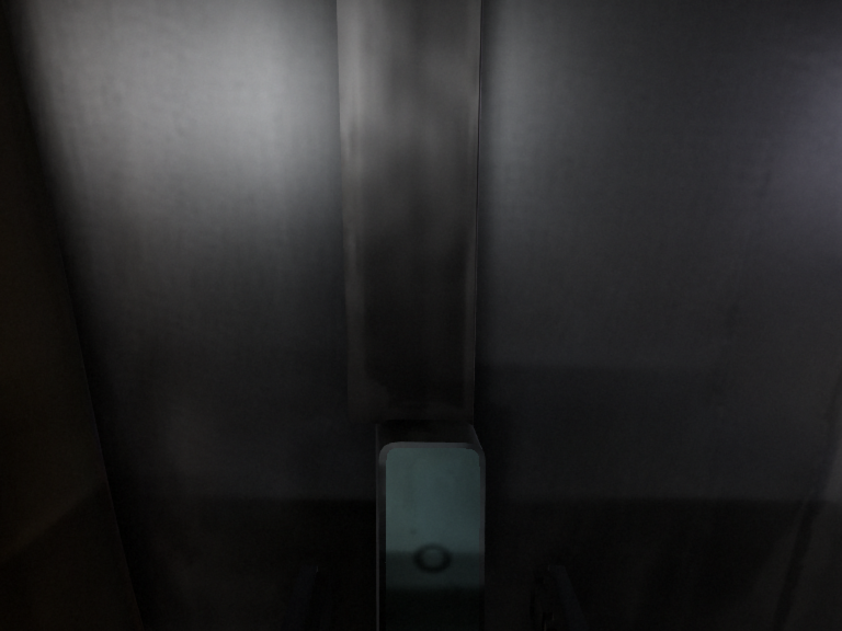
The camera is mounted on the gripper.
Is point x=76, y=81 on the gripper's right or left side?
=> left
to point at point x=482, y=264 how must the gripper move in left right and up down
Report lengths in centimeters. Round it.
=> 1 centimeter to the right, 7 centimeters up
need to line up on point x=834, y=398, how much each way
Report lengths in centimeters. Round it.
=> 9 centimeters to the right, 4 centimeters up
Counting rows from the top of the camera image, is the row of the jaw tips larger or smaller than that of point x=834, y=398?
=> larger
